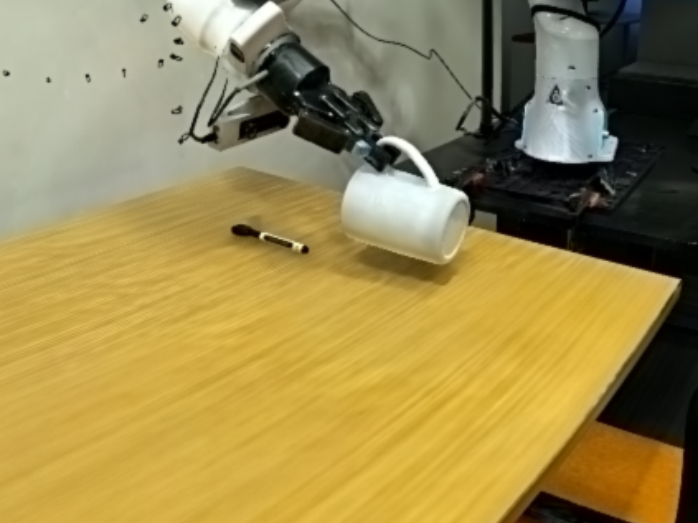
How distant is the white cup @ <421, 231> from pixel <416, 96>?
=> Approximately 118.8 centimetres.
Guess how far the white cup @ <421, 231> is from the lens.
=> Approximately 70.9 centimetres.
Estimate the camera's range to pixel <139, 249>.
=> Approximately 84.8 centimetres.
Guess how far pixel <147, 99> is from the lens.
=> Approximately 116.8 centimetres.
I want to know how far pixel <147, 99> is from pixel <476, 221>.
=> Approximately 135.0 centimetres.
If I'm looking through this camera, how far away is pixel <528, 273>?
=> Approximately 77.5 centimetres.
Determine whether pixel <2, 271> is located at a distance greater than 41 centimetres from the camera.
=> Yes.
